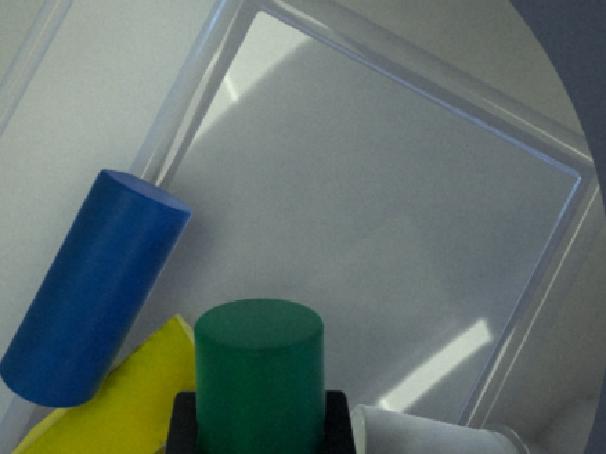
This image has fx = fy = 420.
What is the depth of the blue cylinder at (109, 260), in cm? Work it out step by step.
Actual size ≈ 6.5 cm
Edge pixels: (34, 403), (150, 183)
Apparent size = √((150 − 34)² + (403 − 183)²) = 249 px
Depth = focal length × actual size ÷ apparent size = 420 × 6.5 ÷ 249 = 11.0 cm
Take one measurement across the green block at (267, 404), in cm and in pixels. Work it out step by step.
Actual size ≈ 2.9 cm
Edge pixels: (196, 404), (325, 404)
Apparent size = 325 − 196 = 129 px
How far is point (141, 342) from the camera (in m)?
0.137
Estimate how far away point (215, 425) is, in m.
0.088
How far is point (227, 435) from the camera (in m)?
0.086
